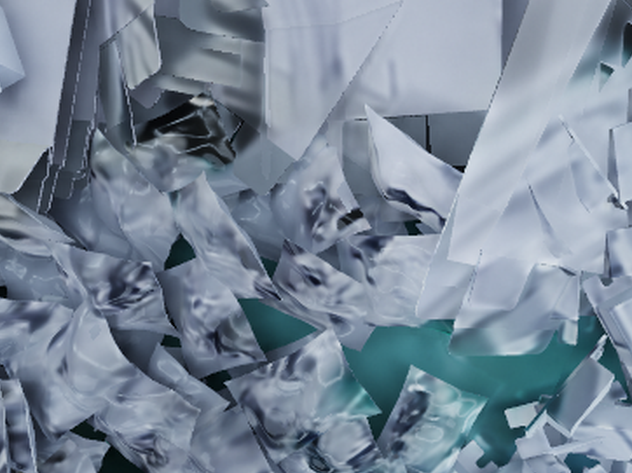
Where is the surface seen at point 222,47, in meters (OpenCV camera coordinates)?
(-0.032, -0.080, 0.202)

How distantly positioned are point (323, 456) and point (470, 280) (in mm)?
108

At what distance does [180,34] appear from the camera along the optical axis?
207 millimetres

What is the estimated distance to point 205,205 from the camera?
0.17 m

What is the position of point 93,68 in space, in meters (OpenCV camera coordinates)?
(-0.086, -0.069, 0.213)

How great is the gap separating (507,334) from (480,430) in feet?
0.22

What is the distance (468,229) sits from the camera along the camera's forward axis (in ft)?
0.44

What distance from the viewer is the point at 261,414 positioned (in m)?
0.18

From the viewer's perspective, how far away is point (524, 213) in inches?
5.66

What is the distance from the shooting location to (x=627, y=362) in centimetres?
15.0

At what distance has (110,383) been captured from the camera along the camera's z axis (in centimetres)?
18.9

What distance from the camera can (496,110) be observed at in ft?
0.40

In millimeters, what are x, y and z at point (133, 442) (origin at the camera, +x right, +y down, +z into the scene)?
(-72, 94, 189)

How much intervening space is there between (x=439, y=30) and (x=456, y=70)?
17 millimetres

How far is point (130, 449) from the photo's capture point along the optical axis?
19.7cm
